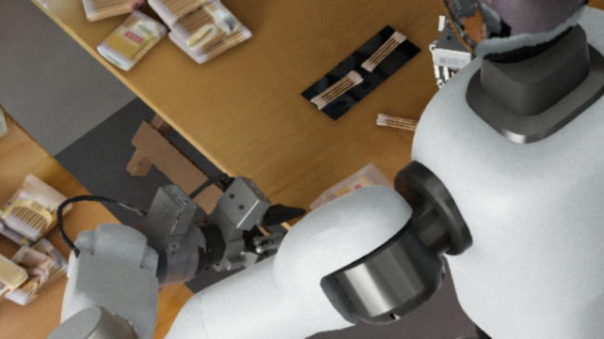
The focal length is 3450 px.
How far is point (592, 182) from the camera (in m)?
3.368
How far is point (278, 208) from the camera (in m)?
4.086
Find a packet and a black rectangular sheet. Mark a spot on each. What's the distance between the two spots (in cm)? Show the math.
Packet: pixel (118, 53), depth ≈ 428.9 cm
Black rectangular sheet: pixel (400, 55), depth ≈ 425.3 cm
Gap in the image plane ≈ 35.0 cm
Depth gap = 428.9 − 425.3 = 3.6 cm
Total distance = √(gap in the image plane² + depth gap²) = √(35.0² + 3.6²) = 35.2 cm
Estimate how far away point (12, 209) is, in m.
4.134
